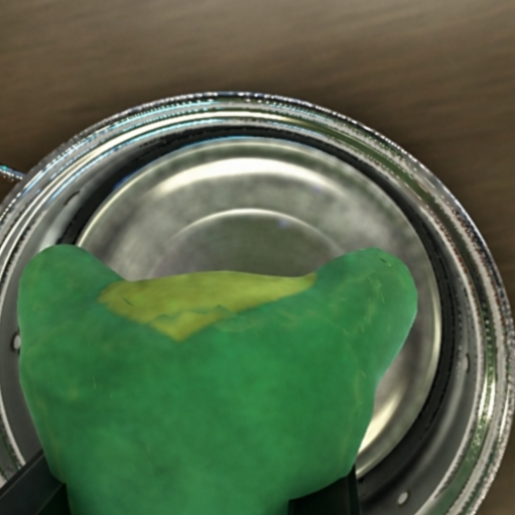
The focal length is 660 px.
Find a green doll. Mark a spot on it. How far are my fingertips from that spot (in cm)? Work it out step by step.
Where the fingertips would meet: at (214, 482), depth: about 9.3 cm
Green doll: at (179, 486), depth: about 6.6 cm
Forward = object depth - fingertip depth = 6.6 - 9.3 = -2.7 cm
Right of the fingertips: about 0.1 cm
Down from the fingertips: about -1.2 cm
Distance = sqrt(forward^2 + right^2 + down^2) = sqrt((-2.7)^2 + 0.1^2 + (-1.2)^2) = 3.0 cm
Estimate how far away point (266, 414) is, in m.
0.067
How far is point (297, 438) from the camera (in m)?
0.068
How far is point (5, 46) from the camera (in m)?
0.139
